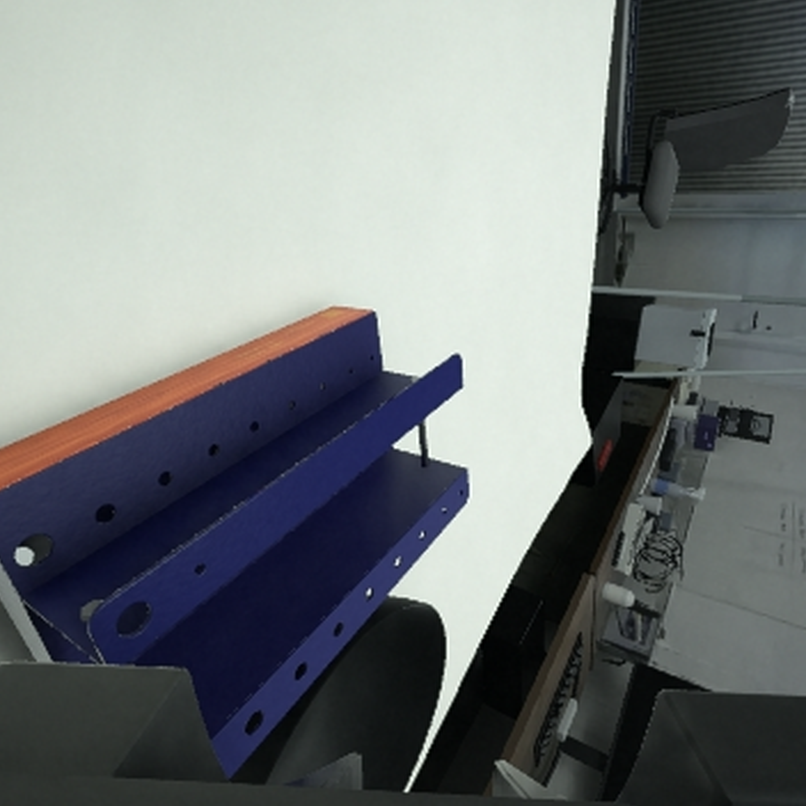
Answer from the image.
vertical offset, wrist-cam image, gripper line to the blue block at pixel (x=278, y=516)
Use cm. Answer: 5 up
How far does the hand need to go straight ahead to be even with the blue block at pixel (x=278, y=516) (cm)? Answer: 5
how far do my fingers have to go to hit the spot at (x=74, y=488), each way
Use cm. Answer: 11 to the left, then 6 up, then 4 forward
How far sideways must you move the gripper to be aligned with the blue block at pixel (x=278, y=516) (cm)? Answer: 5 to the left
What's the remaining forward stroke to the spot at (x=312, y=729) (cm)? Answer: 16
Left/right offset of the spot at (x=312, y=729) with respect to the end effector (cm)? Answer: 8 to the left
